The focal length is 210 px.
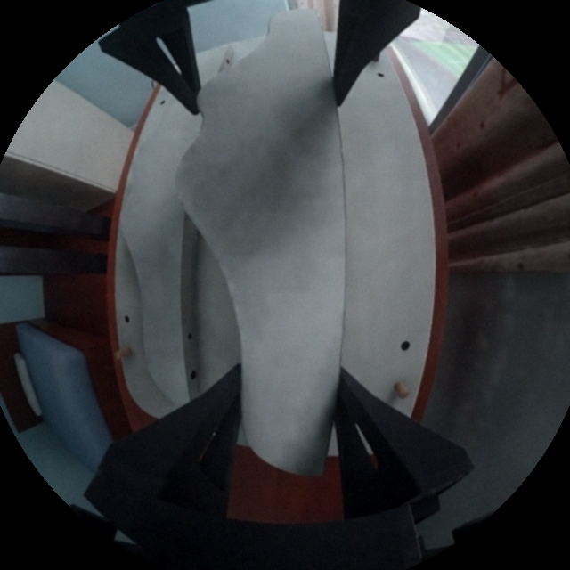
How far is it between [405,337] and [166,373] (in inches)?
7.37

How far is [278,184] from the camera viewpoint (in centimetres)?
8.5

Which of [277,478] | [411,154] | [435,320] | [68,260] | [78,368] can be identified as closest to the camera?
[411,154]

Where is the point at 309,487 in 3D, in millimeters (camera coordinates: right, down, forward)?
(38, 319, 226)

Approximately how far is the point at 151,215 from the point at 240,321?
12.7cm

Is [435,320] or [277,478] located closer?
[435,320]

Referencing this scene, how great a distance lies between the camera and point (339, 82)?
0.072 meters

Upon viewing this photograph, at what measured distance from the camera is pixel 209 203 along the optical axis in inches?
3.35

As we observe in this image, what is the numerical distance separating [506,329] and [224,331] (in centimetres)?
50.3

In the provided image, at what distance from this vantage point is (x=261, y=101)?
8.3 cm

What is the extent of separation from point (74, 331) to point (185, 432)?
1.935 m

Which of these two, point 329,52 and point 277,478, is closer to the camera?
point 329,52

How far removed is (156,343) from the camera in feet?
0.477

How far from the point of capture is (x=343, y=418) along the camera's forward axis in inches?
3.20

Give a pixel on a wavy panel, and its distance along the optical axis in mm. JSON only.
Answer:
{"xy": [288, 255], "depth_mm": 85}

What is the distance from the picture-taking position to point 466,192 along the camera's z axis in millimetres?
325

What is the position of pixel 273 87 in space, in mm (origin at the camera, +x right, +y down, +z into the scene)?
(-6, -110, 83)

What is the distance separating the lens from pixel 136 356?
0.565 feet
